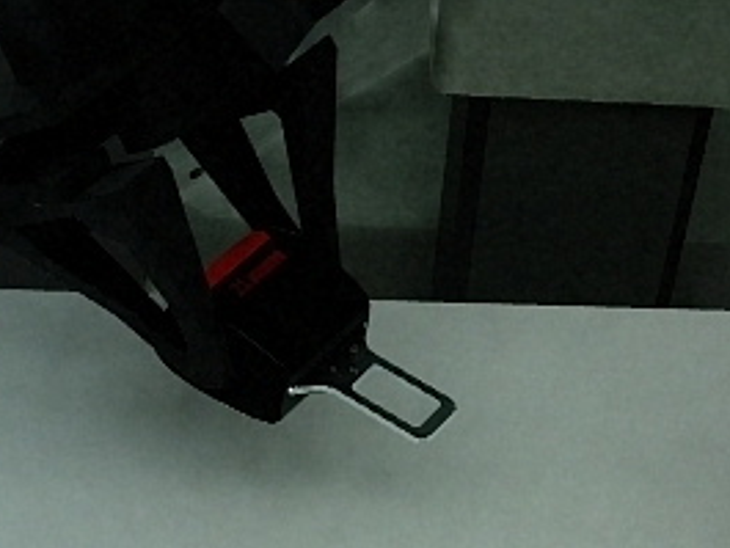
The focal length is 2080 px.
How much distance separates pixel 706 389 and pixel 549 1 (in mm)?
325

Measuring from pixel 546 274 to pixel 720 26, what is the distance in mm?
194

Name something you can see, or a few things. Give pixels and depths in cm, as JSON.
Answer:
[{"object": "black belt extender", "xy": [309, 315], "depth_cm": 59.6}]

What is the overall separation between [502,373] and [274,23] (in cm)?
23.0

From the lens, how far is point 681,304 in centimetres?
135.8

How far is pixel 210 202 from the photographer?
4.286 feet

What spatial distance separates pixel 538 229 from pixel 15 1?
58.7 centimetres

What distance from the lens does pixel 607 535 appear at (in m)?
0.657

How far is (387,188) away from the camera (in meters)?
1.304

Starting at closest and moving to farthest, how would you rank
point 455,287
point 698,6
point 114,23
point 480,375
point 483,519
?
point 114,23
point 483,519
point 480,375
point 698,6
point 455,287

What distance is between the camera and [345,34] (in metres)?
1.322

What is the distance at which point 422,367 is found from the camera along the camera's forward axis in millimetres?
703

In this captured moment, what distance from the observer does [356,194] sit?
130.5cm

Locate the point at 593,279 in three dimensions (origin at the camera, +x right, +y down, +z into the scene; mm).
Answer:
(123, 3, 1134)

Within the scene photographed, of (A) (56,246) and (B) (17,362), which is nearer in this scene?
(A) (56,246)

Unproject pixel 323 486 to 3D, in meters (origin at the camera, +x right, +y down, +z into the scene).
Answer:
(-0.013, 0.068, 0.664)

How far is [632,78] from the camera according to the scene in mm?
1014

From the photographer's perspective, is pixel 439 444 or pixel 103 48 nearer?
pixel 103 48
